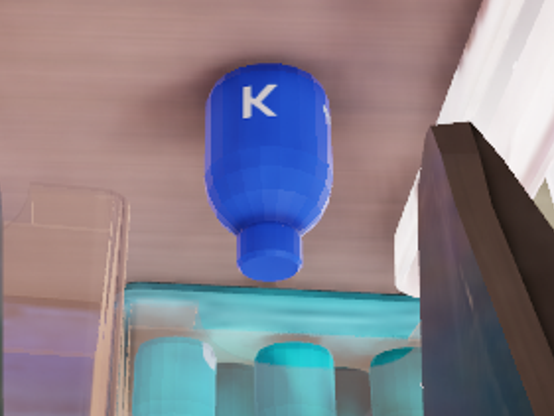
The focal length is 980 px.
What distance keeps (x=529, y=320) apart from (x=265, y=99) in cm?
12.4

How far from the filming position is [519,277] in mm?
83

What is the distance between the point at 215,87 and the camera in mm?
205

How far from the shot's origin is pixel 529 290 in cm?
8.2

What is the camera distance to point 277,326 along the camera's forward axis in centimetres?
32.0

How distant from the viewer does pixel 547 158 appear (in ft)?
0.52

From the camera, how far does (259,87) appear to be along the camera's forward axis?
19.8cm

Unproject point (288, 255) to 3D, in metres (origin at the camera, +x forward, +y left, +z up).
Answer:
(0.189, -0.002, -0.009)

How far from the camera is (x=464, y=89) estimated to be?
7.75 inches

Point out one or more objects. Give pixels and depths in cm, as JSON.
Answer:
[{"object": "blue capsule container", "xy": [292, 168], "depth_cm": 19.1}]

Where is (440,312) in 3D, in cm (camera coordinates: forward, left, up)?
(9.9, -1.6, -1.0)

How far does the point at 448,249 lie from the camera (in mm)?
95
